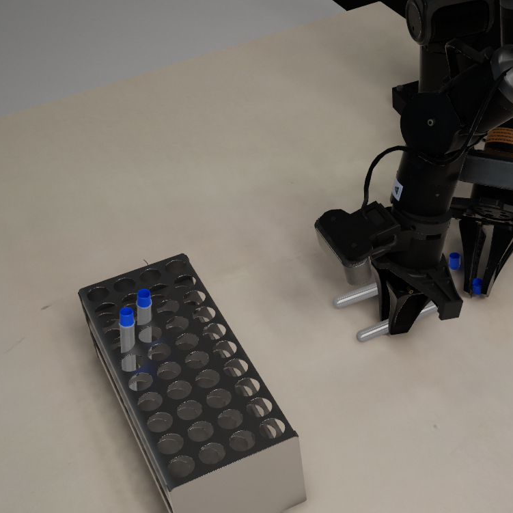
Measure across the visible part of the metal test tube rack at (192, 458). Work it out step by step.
Real size ≈ 12.3 cm
Opposite edges: (129, 424), (254, 366)
Size in pixels = √((254 − 129)² + (424 − 366)²) = 138 px
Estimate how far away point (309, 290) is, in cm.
107.5
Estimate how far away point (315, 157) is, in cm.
127.3
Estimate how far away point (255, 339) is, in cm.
102.1
